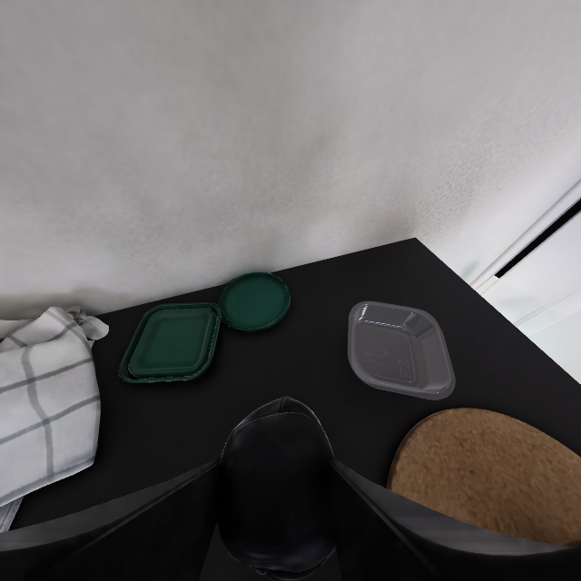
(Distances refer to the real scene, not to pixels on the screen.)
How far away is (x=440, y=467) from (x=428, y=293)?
7.33 inches

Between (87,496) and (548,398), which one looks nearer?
(87,496)

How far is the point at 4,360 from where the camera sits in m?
0.169

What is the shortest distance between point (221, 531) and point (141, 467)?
15.2 centimetres

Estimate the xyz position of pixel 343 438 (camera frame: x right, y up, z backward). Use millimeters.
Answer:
(45, -126, -179)

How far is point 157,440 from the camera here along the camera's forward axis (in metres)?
0.178

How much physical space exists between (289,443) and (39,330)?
26.2 cm

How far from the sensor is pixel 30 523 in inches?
5.87

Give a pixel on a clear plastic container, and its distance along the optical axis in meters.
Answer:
(417,341), 0.229 meters

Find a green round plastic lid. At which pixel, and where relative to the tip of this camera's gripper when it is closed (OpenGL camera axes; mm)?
(247, 294), offset (-49, 71, -180)

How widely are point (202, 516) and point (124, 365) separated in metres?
0.201

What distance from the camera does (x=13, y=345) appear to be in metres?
0.189

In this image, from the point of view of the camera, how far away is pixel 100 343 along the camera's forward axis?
233 mm

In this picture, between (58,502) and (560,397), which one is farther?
(560,397)

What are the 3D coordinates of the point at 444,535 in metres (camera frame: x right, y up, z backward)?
(0.022, -0.035, -0.030)

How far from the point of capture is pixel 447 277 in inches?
11.46

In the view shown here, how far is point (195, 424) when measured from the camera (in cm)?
18.6

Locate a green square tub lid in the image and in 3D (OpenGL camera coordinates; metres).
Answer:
[188, 342], at (-0.112, -0.057, -0.229)

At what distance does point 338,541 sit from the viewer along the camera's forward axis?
0.224ft

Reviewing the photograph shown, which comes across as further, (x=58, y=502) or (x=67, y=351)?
(x=67, y=351)
